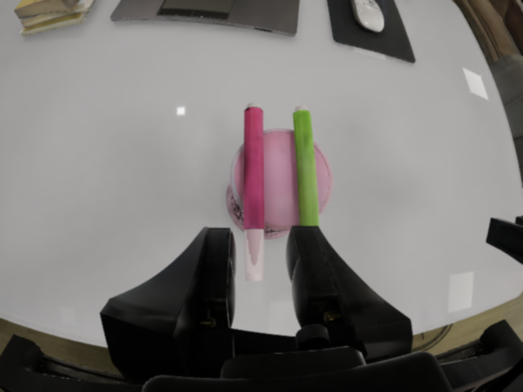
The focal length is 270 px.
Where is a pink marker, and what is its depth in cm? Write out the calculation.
Pixel: (249, 182)
Edges: (243, 165), (263, 165)
Span in pixels = 263 - 243 = 20 px
Physical span: about 1.4 cm
Distance = focal length * physical span / span in pixels = 270 * 1.4 / 20 = 18.9 cm
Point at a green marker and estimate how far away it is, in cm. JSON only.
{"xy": [310, 204], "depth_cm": 18.3}
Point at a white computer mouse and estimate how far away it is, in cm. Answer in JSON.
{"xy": [364, 10], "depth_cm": 34.3}
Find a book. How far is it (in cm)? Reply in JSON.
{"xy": [26, 21], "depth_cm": 26.9}
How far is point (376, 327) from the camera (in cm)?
6.3
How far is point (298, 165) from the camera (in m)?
0.19
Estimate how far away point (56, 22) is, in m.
0.29
